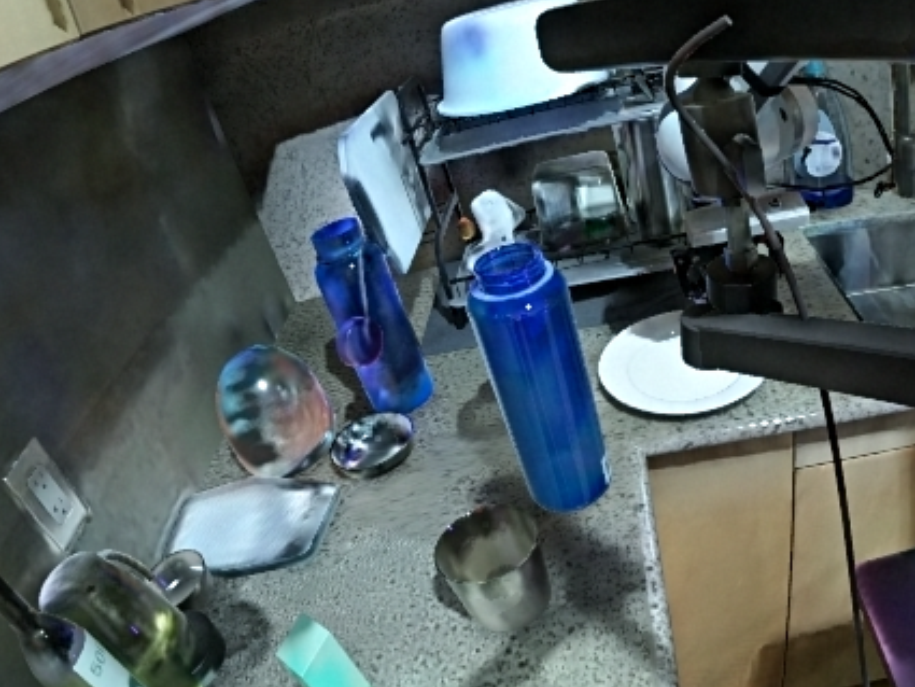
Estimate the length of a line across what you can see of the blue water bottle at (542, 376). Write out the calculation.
Real size: about 9.0 cm
Edges: (493, 389), (587, 366)
Apparent size = sqrt((587 - 493)^2 + (389 - 366)^2) = 97 px
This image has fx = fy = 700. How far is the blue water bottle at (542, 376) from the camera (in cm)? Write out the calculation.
Depth = focal length * real size / apparent size = 700 * 9.0 / 97 = 64.9 cm
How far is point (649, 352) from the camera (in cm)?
91.6
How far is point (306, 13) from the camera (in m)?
0.984
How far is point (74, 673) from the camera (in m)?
0.457
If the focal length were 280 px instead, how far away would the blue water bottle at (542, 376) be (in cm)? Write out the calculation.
Depth = focal length * real size / apparent size = 280 * 9.0 / 97 = 26.0 cm
